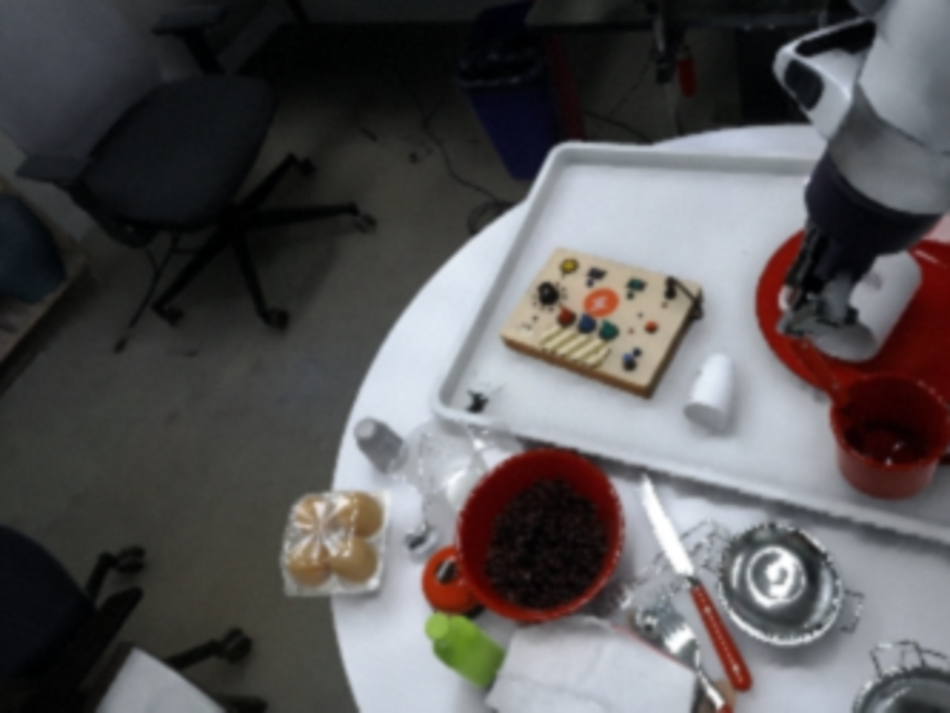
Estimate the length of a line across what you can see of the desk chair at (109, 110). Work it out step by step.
True span: about 67.9 cm
Edge pixels: (38, 182), (215, 5)
Span in pixels = sqrt((215 - 38)^2 + (182 - 5)^2) = 250 px
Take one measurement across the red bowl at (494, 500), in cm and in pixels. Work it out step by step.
True span: about 16.2 cm
Edge pixels: (476, 598), (601, 473)
Span in pixels = sqrt((601 - 476)^2 + (598 - 473)^2) = 177 px
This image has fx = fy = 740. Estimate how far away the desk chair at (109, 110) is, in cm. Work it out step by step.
Distance from the camera = focal length * true span / span in pixels = 740 * 67.9 / 250 = 201.0 cm
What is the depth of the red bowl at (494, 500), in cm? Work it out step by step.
Distance from the camera = focal length * true span / span in pixels = 740 * 16.2 / 177 = 67.7 cm
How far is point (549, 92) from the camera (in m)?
1.927
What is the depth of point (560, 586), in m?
0.682
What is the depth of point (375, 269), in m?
2.172
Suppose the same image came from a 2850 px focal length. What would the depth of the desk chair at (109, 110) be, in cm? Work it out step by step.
Distance from the camera = focal length * true span / span in pixels = 2850 * 67.9 / 250 = 774.1 cm
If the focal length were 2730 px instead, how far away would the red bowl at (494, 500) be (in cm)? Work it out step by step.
Distance from the camera = focal length * true span / span in pixels = 2730 * 16.2 / 177 = 249.9 cm
